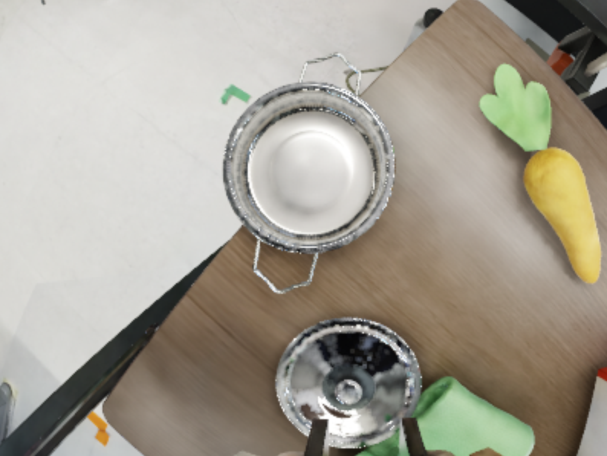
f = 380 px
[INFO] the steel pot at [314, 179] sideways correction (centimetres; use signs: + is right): -3.0
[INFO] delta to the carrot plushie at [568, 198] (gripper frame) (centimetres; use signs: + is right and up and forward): [13.2, 11.6, 5.5]
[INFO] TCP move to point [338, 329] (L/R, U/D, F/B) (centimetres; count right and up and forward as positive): [-1.5, 3.1, 7.9]
